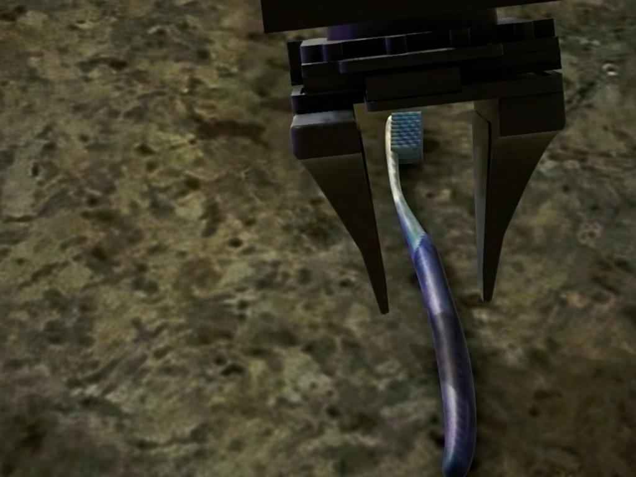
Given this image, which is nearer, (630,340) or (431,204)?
(630,340)

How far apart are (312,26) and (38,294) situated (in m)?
0.221

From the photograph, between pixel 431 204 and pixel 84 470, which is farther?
pixel 431 204

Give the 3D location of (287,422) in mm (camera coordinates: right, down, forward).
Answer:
(-11, 65, 628)

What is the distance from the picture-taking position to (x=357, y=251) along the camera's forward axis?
2.249 feet

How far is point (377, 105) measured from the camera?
542 mm

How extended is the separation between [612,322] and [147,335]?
17.3cm

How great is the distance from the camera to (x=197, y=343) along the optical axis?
2.142 ft

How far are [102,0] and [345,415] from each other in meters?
0.257

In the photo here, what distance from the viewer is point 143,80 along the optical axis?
75.5 centimetres

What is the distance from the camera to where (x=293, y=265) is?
0.680 meters

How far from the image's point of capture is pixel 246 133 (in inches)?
28.82

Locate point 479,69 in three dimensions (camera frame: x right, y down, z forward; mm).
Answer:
(50, -52, 548)

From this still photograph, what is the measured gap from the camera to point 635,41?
77.3cm

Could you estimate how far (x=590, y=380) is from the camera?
25.25 inches

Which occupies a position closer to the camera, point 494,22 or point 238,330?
point 494,22

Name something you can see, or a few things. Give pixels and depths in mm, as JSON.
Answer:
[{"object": "dark blue toothbrush", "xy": [430, 270], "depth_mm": 663}]

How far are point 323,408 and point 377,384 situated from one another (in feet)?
0.074
